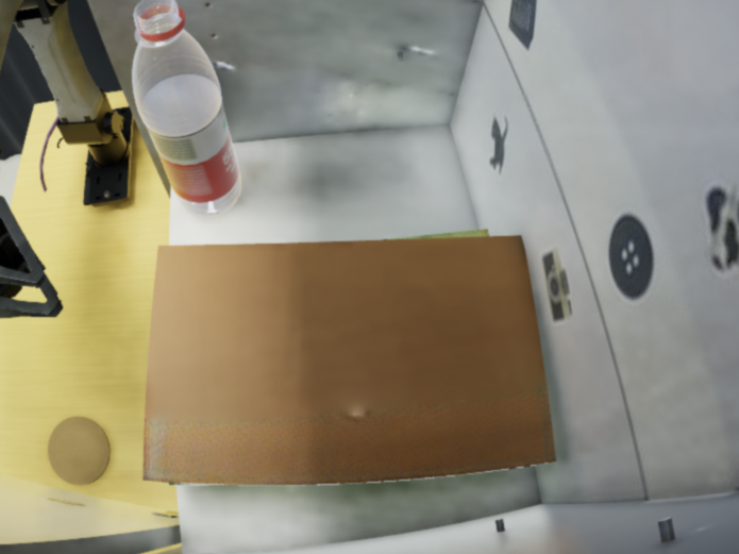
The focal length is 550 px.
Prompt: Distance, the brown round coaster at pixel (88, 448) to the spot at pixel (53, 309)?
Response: roughly 0.413 m

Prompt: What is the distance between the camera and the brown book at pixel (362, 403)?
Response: roughly 0.342 m

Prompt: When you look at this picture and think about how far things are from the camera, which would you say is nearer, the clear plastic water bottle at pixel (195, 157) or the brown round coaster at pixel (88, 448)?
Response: the clear plastic water bottle

